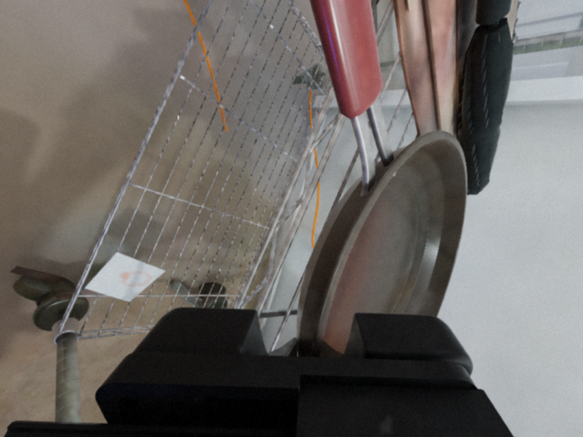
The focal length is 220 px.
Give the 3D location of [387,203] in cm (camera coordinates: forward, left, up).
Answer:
(19.4, -8.9, 1.3)

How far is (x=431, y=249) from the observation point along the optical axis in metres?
0.269

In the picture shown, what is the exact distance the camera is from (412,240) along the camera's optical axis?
0.252 metres

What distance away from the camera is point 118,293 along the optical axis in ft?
1.686

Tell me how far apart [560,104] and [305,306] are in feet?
2.592

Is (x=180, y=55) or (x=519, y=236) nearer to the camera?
(x=519, y=236)

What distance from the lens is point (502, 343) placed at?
0.497 metres

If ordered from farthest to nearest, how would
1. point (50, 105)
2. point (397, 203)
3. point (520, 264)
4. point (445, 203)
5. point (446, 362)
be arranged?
1. point (50, 105)
2. point (520, 264)
3. point (445, 203)
4. point (397, 203)
5. point (446, 362)

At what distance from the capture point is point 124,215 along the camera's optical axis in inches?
26.85

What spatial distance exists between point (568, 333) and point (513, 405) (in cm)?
21.2

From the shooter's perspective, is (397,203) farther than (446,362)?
Yes

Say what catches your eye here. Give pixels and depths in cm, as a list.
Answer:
- flat brown slab (445, 56): 19.6 cm
- black furled folding umbrella (489, 99): 21.5 cm
- frying pan (399, 250): 23.4 cm
- flat white rectangle (117, 276): 50.4 cm

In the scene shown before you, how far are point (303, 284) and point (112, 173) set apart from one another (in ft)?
2.317

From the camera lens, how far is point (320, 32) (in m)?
0.076

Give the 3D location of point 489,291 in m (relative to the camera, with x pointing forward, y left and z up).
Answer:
(0.523, -0.517, -0.189)

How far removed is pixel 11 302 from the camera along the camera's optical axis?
59.3 cm

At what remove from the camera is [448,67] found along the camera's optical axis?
0.208 meters

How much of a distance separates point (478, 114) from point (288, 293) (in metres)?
0.939
